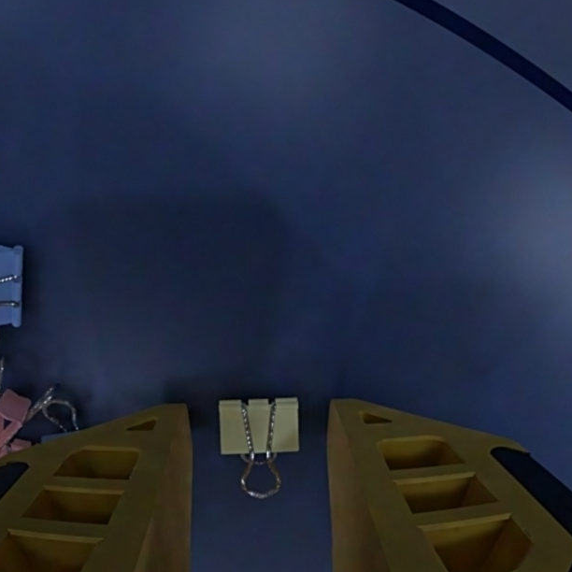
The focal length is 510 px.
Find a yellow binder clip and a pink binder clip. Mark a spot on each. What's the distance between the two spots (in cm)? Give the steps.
Yellow binder clip: pixel (236, 423), depth ≈ 9.2 cm
Pink binder clip: pixel (14, 407), depth ≈ 8.9 cm
Gap across the image ≈ 4.2 cm
Depth gap = 9.2 − 8.9 = 0.3 cm
Total distance = √(gap across the image² + depth gap²) = √(4.2² + 0.3²) = 4.2 cm
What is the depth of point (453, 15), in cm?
6.1
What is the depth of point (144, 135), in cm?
7.1
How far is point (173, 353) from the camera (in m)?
0.090
